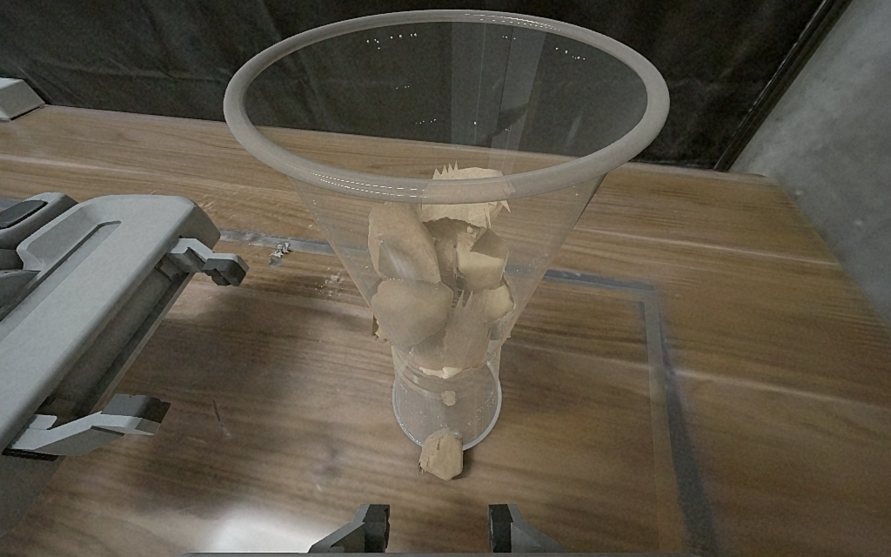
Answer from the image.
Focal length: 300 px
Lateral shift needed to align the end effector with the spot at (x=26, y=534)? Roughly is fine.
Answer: 11 in to the left
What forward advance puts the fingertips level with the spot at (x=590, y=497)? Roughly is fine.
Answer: approx. 3 in
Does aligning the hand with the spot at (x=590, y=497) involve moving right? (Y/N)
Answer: Y
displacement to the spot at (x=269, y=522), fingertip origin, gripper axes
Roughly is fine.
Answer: 5 in to the left, then 2 in down, then 3 in forward
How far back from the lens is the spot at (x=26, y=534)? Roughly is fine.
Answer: approx. 8 in
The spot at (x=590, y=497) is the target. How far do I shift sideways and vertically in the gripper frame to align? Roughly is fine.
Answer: 4 in to the right, then 1 in down
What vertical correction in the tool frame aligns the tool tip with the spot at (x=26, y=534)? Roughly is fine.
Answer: 2 in down
